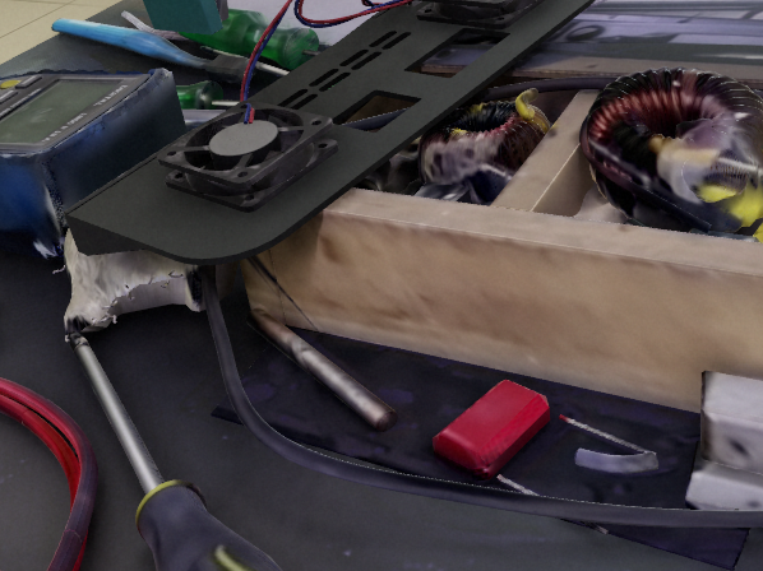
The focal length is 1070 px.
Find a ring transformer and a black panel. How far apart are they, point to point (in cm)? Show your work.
Ring transformer: pixel (685, 154), depth ≈ 27.9 cm
Black panel: pixel (278, 177), depth ≈ 31.1 cm
Offset across the image ≈ 10.7 cm
Depth offset = 31.1 − 27.9 = 3.2 cm
Total distance = √(offset across the image² + depth offset²) = √(10.7² + 3.2²) = 11.2 cm
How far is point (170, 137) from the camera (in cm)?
42.3
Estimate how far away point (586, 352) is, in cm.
27.9
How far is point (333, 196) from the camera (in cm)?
30.3
